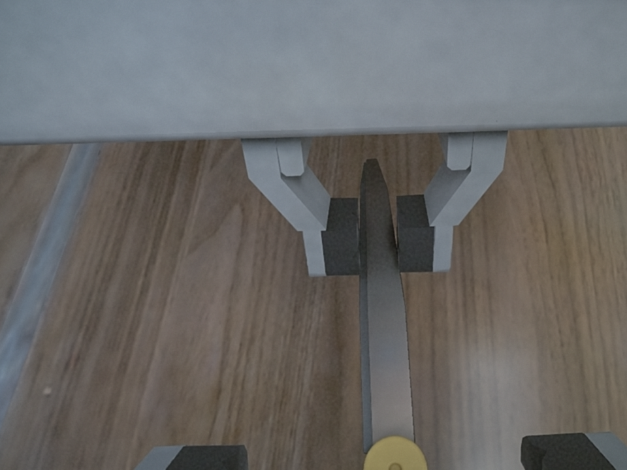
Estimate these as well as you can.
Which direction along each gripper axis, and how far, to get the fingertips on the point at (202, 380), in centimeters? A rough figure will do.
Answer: left 9, down 4 and forward 16
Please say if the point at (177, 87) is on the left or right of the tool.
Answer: left
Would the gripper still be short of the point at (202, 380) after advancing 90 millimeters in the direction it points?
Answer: Yes
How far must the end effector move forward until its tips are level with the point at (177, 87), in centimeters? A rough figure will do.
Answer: 2
